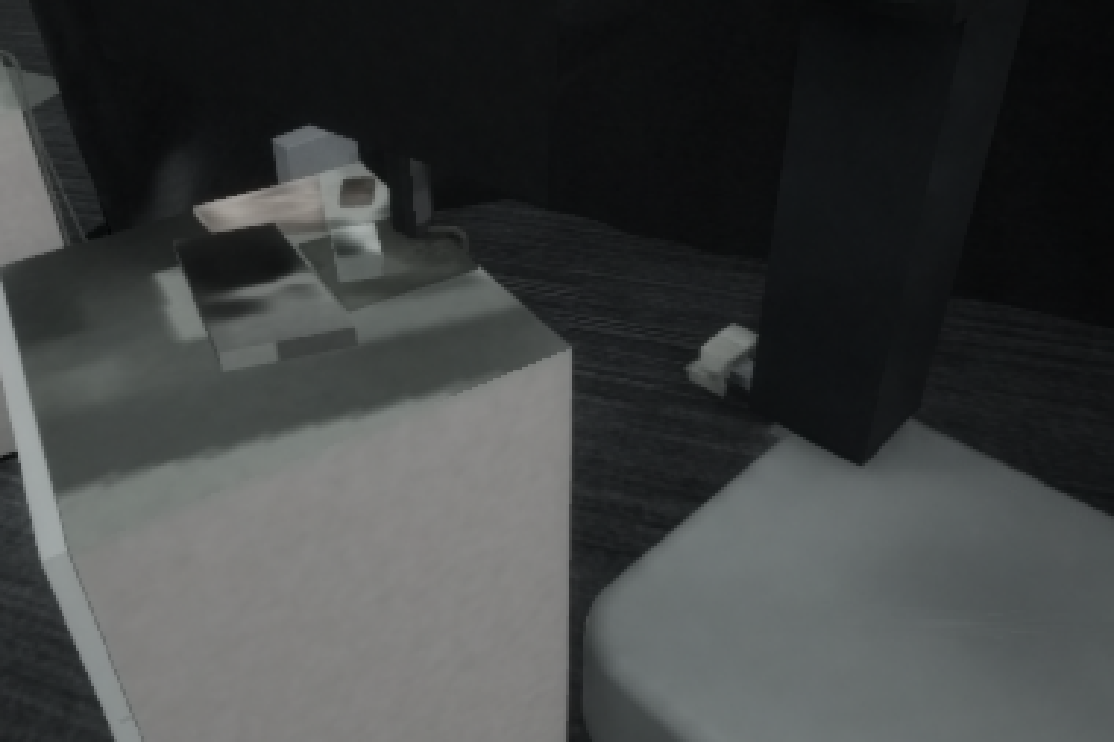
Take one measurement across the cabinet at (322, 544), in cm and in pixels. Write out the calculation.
Physical size ≈ 39.8 cm
Opposite edges: (64, 620), (571, 473)
Apparent size = √((571 - 64)² + (620 - 473)²) = 528 px
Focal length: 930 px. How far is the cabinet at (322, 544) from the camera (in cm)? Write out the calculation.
Distance from the camera = focal length × physical size / apparent size = 930 × 39.8 / 528 = 70.1 cm
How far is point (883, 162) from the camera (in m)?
0.864
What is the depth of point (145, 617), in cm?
62.9
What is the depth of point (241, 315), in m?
0.751
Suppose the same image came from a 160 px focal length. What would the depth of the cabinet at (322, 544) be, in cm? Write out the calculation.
Distance from the camera = focal length × physical size / apparent size = 160 × 39.8 / 528 = 12.1 cm
